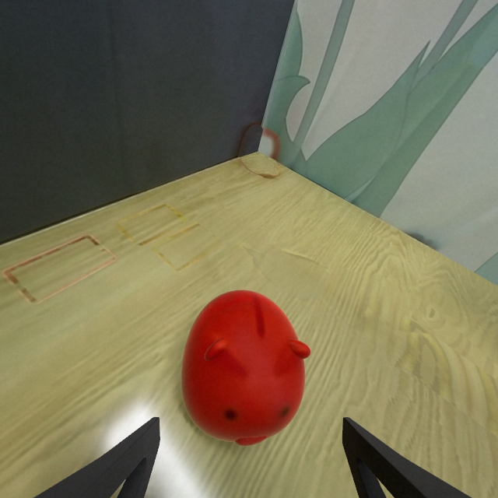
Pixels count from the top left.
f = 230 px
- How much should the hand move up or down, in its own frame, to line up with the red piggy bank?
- 11 millimeters up
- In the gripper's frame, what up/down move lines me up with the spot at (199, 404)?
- 20 millimeters down
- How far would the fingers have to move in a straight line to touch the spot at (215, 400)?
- about 44 millimeters
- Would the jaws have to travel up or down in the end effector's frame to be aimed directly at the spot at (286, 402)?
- down
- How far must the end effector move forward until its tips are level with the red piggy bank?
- about 43 millimeters
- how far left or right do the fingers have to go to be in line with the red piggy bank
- 10 millimeters to the left
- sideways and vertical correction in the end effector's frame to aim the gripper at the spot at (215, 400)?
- 23 millimeters to the left / 13 millimeters down
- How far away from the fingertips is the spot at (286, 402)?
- about 53 millimeters
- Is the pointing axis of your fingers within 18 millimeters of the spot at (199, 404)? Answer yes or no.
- no
